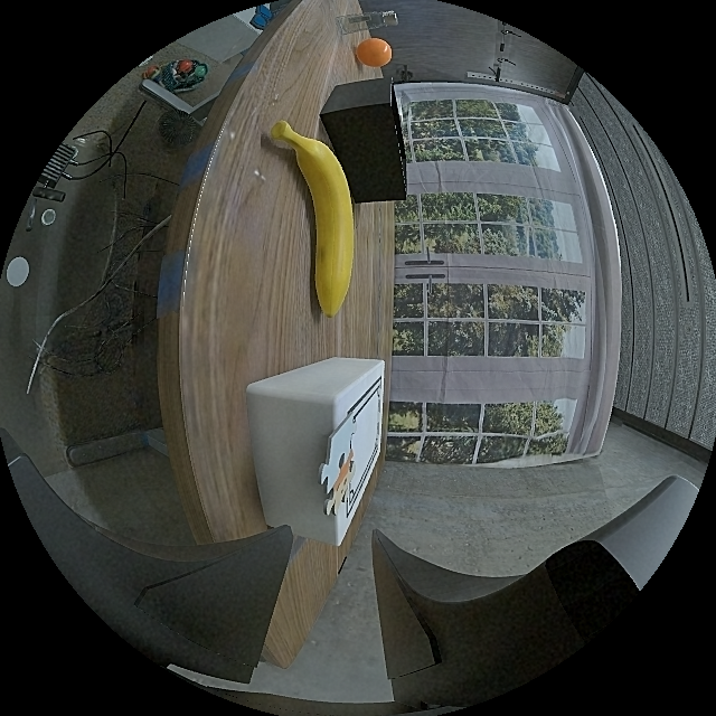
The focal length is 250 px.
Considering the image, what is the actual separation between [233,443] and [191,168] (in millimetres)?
162

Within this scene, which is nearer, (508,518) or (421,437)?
(508,518)

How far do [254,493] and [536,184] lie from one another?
1123mm

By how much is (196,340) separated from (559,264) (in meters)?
0.985

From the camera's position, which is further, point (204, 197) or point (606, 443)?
point (606, 443)

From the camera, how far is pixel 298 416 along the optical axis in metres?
0.135

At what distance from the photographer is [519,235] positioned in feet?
2.166

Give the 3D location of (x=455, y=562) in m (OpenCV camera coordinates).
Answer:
(0.203, 0.423, 0.375)

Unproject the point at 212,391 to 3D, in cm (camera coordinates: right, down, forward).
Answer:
(-7.6, 1.7, 11.5)

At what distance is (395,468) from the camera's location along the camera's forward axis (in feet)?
2.642

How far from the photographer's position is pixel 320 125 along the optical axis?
19.0cm

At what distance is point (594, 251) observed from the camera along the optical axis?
0.566 metres

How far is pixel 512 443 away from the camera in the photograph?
745mm

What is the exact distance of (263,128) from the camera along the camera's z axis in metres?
0.115

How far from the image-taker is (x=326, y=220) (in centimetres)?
20.0

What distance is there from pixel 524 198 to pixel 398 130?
672mm

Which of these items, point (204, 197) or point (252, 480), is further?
point (252, 480)
